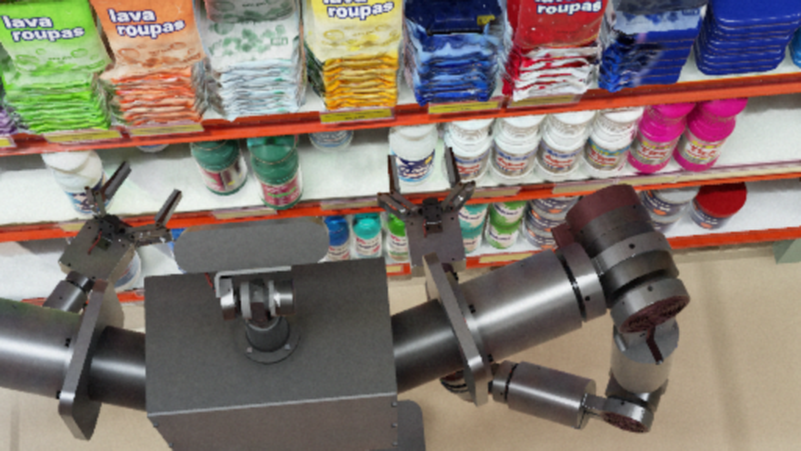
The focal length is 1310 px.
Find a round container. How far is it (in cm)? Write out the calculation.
Location: (506, 232)
Opposite edges: (485, 230), (517, 233)
Apparent size = sqrt((517 - 485)^2 + (233 - 230)^2) = 32 px
Physical size: about 6.6 cm
Depth = focal length * physical size / apparent size = 1310 * 6.6 / 32 = 270.2 cm
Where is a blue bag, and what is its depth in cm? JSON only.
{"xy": [424, 58], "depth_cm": 177.8}
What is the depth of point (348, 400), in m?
1.42
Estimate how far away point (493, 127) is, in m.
2.12
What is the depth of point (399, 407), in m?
2.64
